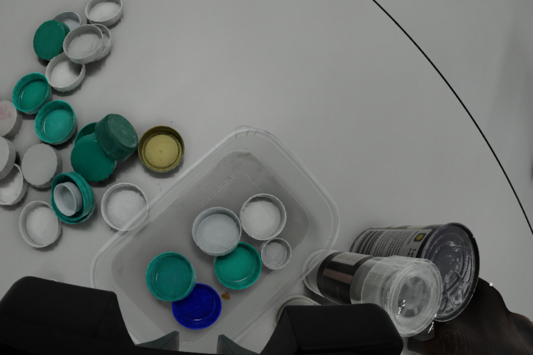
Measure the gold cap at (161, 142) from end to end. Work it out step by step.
Real span ≈ 4.1 cm
Endpoints: (161, 125), (161, 172)
Span in pixels = 172 - 125 = 47 px
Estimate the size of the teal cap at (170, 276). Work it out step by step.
Real span ≈ 4.0 cm
Endpoints: (170, 251), (170, 301)
Span in pixels = 301 - 251 = 50 px
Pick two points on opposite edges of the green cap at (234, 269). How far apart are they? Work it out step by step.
Real span ≈ 4.0 cm
Endpoints: (218, 279), (259, 255)
Span in pixels = √((259 - 218)² + (279 - 255)²) = 48 px
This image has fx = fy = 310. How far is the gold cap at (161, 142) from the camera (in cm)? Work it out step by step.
Distance from the camera = focal length × real span / span in pixels = 310 × 4.1 / 47 = 27.0 cm
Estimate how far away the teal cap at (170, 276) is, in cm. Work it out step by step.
Distance from the camera = focal length × real span / span in pixels = 310 × 4.0 / 50 = 24.8 cm
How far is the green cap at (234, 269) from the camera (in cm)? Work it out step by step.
Distance from the camera = focal length × real span / span in pixels = 310 × 4.0 / 48 = 25.8 cm
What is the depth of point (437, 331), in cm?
23.6
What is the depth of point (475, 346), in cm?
19.2
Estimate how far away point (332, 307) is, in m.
0.05
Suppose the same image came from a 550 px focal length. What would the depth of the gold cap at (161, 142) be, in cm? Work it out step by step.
Distance from the camera = focal length × real span / span in pixels = 550 × 4.1 / 47 = 48.0 cm
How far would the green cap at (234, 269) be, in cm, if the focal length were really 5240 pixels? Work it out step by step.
Distance from the camera = focal length × real span / span in pixels = 5240 × 4.0 / 48 = 436.7 cm
